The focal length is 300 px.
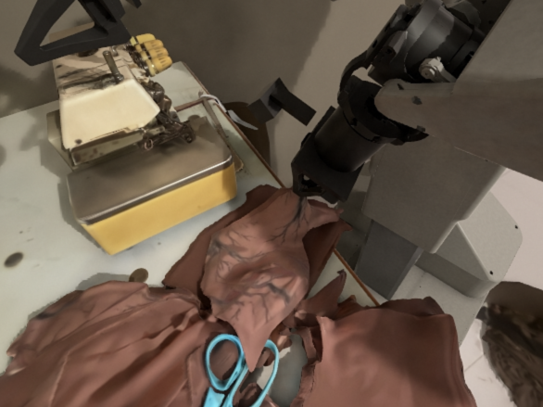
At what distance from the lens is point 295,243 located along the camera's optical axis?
0.40m

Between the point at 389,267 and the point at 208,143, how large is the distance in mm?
566

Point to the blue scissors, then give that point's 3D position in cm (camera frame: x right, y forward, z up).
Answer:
(214, 403), at (-5.3, 28.1, -18.5)

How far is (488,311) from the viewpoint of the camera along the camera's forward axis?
104.3 centimetres

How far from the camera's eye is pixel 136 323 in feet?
1.07

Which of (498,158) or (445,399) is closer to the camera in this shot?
(498,158)

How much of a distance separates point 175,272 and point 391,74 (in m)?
0.33

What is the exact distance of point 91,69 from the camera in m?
0.36

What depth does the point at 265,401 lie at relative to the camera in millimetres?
293

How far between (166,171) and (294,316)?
241 millimetres

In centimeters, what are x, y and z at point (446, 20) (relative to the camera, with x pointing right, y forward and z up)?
(11.2, 19.7, 11.7)

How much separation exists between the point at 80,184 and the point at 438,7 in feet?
1.36

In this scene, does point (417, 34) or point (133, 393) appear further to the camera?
point (133, 393)

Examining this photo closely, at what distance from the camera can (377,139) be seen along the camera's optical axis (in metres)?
0.26

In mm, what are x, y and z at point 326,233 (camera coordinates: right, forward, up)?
(74, 416, -40)

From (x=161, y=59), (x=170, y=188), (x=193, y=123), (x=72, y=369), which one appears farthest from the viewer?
(x=193, y=123)

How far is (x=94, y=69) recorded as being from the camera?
0.36 meters

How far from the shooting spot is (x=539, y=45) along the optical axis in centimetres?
14.8
